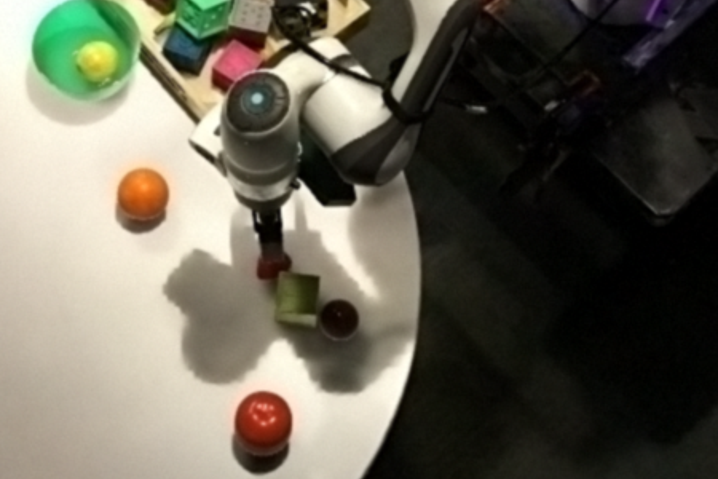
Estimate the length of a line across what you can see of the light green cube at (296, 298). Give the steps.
True size ≈ 7.2 cm
Opposite edges: (294, 325), (299, 273)
Size in pixels = √((299 - 294)² + (325 - 273)²) = 52 px
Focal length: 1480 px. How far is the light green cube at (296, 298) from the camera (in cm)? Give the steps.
Distance = focal length × true size / size in pixels = 1480 × 7.2 / 52 = 204.9 cm
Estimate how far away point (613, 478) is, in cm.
256.9
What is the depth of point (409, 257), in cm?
198.8
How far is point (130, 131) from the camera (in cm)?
208.6
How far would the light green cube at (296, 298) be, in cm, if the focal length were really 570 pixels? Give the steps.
Distance = focal length × true size / size in pixels = 570 × 7.2 / 52 = 78.9 cm
